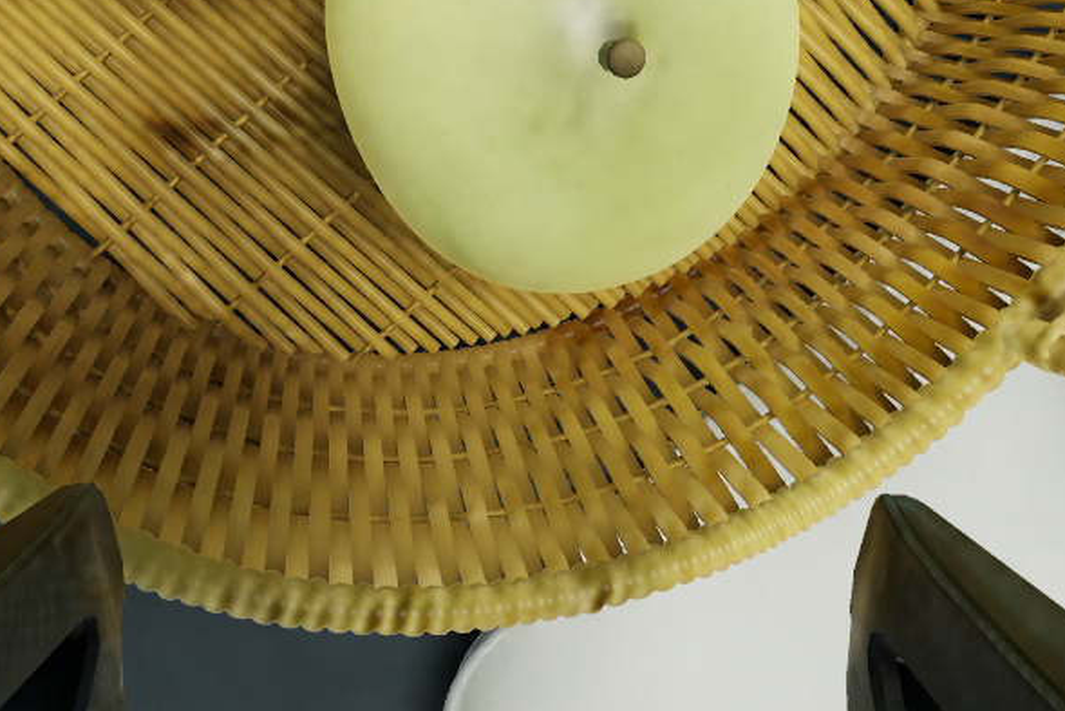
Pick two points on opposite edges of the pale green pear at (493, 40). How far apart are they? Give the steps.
Actual size ≈ 6.7 cm
Opposite edges: (327, 40), (798, 40)
Size in pixels = 798 − 327 = 471 px
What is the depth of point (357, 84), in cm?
15.2
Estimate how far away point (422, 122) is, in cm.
14.4
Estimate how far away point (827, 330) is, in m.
0.189
